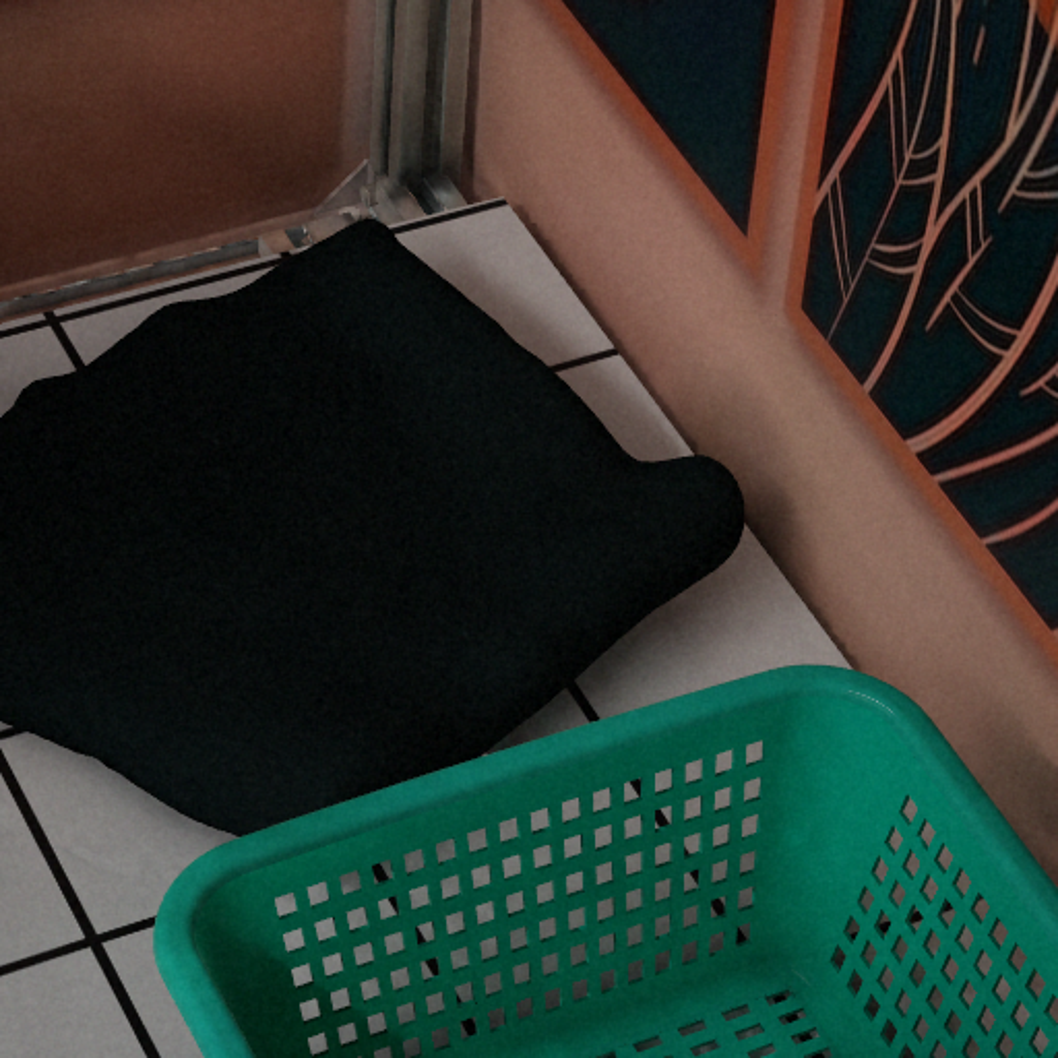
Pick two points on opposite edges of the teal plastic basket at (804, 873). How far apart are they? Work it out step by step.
Physical size ≈ 25.9 cm
Edge pixels: (194, 860), (1036, 860)
Size in the image = 1036 - 194 = 842 px
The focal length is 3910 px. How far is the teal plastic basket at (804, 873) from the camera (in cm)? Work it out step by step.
Depth = focal length × physical size / size in the image = 3910 × 25.9 / 842 = 120.3 cm
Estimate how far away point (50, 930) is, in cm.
130.7
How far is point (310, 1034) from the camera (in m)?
1.231
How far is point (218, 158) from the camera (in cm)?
163.1
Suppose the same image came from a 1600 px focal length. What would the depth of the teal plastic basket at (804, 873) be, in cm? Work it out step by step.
Depth = focal length × physical size / size in the image = 1600 × 25.9 / 842 = 49.2 cm
